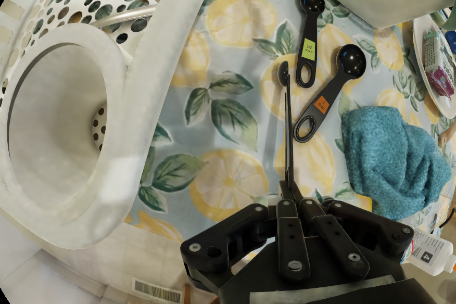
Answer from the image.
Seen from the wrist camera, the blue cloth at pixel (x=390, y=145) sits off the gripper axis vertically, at 3.6 cm up.
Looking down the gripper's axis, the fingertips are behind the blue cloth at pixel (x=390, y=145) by 2.0 cm.
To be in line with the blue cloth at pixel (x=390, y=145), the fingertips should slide 12.1 cm to the right.
